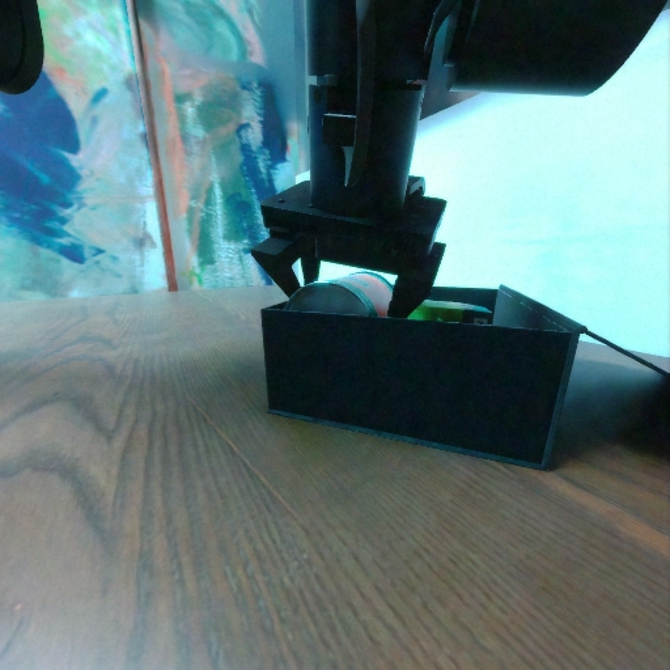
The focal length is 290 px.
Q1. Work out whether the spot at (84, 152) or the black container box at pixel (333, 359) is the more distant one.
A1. The spot at (84, 152)

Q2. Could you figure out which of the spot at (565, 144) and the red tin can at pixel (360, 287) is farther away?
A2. The spot at (565, 144)

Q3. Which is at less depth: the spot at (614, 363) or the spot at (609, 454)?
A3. The spot at (609, 454)

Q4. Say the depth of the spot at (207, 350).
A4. Roughly 356 mm

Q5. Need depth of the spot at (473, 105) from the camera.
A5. Roughly 503 mm

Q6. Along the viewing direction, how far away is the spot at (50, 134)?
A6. Roughly 685 mm

